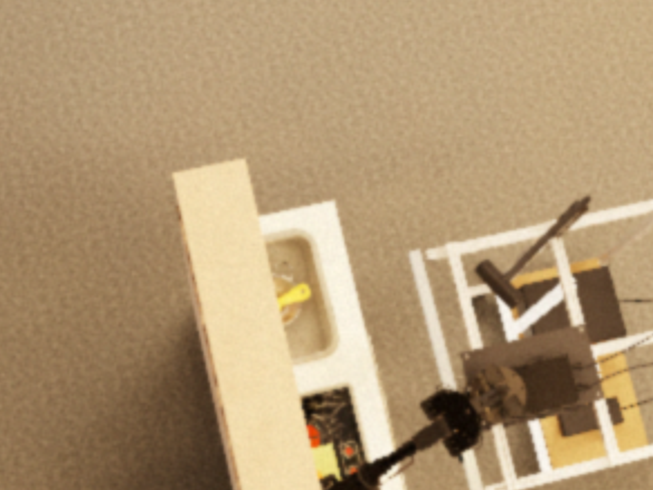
distance from camera to the spot at [446, 215]? (in metres)
=> 3.48 m.
Straight-line distance, the spot at [553, 464] to the spot at [226, 484]? (in metres)
=> 0.72 m.
Please give distance of the spot at [307, 43] from the spot at [83, 191]. (in metres)
=> 0.62 m.
Camera-to-spot at [83, 191] range? (in metres)
=> 3.45 m.
What is the distance between the camera and the spot at [553, 464]? (in metres)
=> 3.29 m.
How far does the camera sit from the spot at [307, 43]? (in metres)
=> 3.55 m.
How far is it from the spot at [289, 81] over to the spot at [446, 215]? (in metres)
=> 0.48 m.
